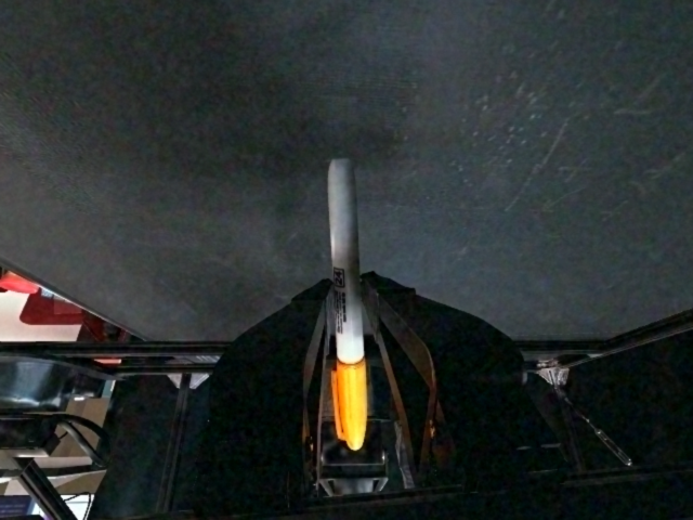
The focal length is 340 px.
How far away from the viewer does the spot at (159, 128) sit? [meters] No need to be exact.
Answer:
0.17 metres or so.
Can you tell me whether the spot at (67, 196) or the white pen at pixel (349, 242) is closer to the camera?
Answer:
The white pen at pixel (349, 242), by the look of it.
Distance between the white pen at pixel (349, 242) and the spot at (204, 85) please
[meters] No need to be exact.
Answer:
Somewhere around 0.10 metres.
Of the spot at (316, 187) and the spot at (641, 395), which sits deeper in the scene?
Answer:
the spot at (641, 395)
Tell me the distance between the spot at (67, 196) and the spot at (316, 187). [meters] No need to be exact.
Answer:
Around 0.16 metres, point to point.
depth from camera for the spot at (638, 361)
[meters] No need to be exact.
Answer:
0.53 metres from the camera.
